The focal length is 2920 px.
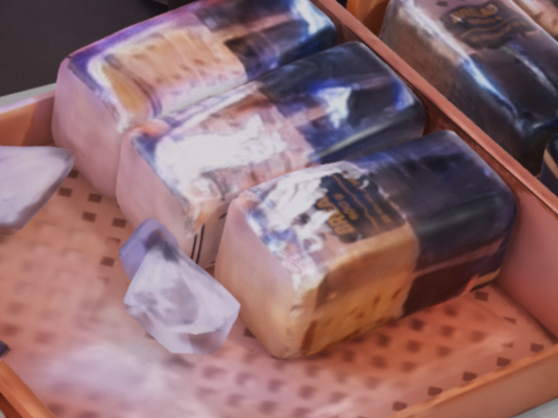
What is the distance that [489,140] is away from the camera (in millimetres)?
2534

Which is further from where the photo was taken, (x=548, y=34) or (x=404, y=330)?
(x=548, y=34)

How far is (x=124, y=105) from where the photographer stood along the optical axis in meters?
2.506

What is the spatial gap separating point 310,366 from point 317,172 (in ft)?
0.539

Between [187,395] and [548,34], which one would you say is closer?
[187,395]

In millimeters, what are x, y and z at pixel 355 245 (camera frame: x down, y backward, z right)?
(30, -2412, 63)

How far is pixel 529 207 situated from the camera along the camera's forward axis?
98.22 inches

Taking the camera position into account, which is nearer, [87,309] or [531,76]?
[87,309]

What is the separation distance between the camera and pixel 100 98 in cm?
251.5

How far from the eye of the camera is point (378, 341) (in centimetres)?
248.1

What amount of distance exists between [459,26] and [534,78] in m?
0.090

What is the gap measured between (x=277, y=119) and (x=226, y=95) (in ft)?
0.169

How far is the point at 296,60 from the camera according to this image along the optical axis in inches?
101.74

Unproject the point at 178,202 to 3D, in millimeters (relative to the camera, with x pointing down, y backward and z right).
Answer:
(-5, -2452, -84)

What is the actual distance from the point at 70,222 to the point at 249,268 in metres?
0.203

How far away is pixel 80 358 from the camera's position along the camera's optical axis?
2.413 metres

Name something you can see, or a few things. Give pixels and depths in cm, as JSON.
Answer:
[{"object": "bagged loaves", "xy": [320, 253], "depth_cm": 239.7}]

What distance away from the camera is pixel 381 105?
8.375ft
